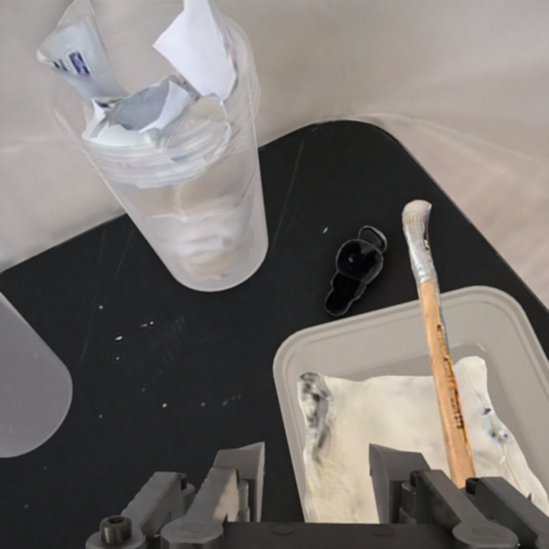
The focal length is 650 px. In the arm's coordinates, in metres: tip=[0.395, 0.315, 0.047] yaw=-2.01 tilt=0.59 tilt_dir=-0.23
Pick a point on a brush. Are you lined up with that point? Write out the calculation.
Brush: at (457, 459)
Spot straight below the gripper: (331, 497)
Offset right in the picture ~ 0.053 m
Offset up in the picture ~ 0.009 m
Picture right, in the arm's axes = (cos(yaw), sin(yaw)) = (cos(-2.01), sin(-2.01)) = (-0.425, -0.905)
Picture up, in the arm's axes = (-sin(yaw), cos(yaw)) = (0.905, -0.425)
Move = offset right * picture right + offset up * picture up = 0.053 * (-0.425, -0.905) + 0.009 * (0.905, -0.425) = (-0.014, -0.052) m
New position = tip + move = (0.395, 0.315) + (-0.014, -0.052) = (0.381, 0.263) m
Length of the move = sqrt((-0.014)**2 + (-0.052)**2) = 0.054 m
Lined up (within 0.02 m)? 0.054 >= 0.02, so no
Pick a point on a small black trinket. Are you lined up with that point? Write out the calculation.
Small black trinket: at (354, 254)
Spot straight below the gripper: (331, 497)
Offset right in the picture ~ 0.016 m
Offset up in the picture ~ 0.128 m
Picture right, in the arm's axes = (cos(yaw), sin(yaw)) = (cos(-2.01), sin(-2.01)) = (-0.425, -0.905)
Picture up, in the arm's axes = (-sin(yaw), cos(yaw)) = (0.905, -0.425)
Move = offset right * picture right + offset up * picture up = 0.016 * (-0.425, -0.905) + 0.128 * (0.905, -0.425) = (0.109, -0.069) m
New position = tip + move = (0.395, 0.315) + (0.109, -0.069) = (0.504, 0.246) m
Length of the move = sqrt(0.109**2 + (-0.069)**2) = 0.129 m
Lined up (within 0.02 m)? 0.129 >= 0.02, so no
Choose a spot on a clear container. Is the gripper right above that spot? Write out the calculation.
Clear container: at (217, 249)
Spot straight below the gripper: (331, 497)
Offset right in the picture ~ -0.053 m
Offset up in the picture ~ 0.120 m
Picture right, in the arm's axes = (cos(yaw), sin(yaw)) = (cos(-2.01), sin(-2.01)) = (-0.425, -0.905)
Picture up, in the arm's axes = (-sin(yaw), cos(yaw)) = (0.905, -0.425)
Move = offset right * picture right + offset up * picture up = -0.053 * (-0.425, -0.905) + 0.120 * (0.905, -0.425) = (0.131, -0.003) m
New position = tip + move = (0.395, 0.315) + (0.131, -0.003) = (0.526, 0.312) m
Length of the move = sqrt(0.131**2 + (-0.003)**2) = 0.131 m
Lined up (within 0.02 m)? 0.131 >= 0.02, so no
